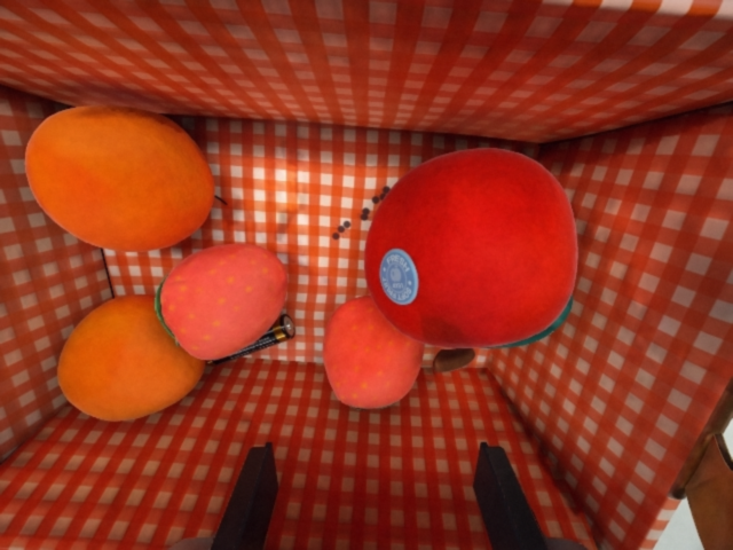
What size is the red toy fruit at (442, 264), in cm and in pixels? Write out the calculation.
Actual size: about 7.4 cm
Edge pixels: (369, 290), (573, 218)
Size in pixels = sqrt((573 - 369)^2 + (290 - 218)^2) = 216 px
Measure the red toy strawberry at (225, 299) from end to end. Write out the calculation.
Actual size: about 4.6 cm
Edge pixels: (193, 253), (255, 341)
Size in pixels = sqrt((255 - 193)^2 + (341 - 253)^2) = 108 px
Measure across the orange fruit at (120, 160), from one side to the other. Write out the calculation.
Actual size: about 5.2 cm
Edge pixels: (120, 105), (120, 250)
Size in pixels = 250 - 105 = 145 px
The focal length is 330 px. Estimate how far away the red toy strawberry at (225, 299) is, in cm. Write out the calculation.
Depth = focal length * actual size / size in pixels = 330 * 4.6 / 108 = 14.1 cm
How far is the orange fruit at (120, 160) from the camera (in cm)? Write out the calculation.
Depth = focal length * actual size / size in pixels = 330 * 5.2 / 145 = 11.8 cm
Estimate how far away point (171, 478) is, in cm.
14.0
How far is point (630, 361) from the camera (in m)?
0.12
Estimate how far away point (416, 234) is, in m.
0.11
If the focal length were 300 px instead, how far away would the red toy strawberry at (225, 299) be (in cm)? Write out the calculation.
Depth = focal length * actual size / size in pixels = 300 * 4.6 / 108 = 12.8 cm
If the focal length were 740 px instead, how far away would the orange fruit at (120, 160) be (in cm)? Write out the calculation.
Depth = focal length * actual size / size in pixels = 740 * 5.2 / 145 = 26.5 cm
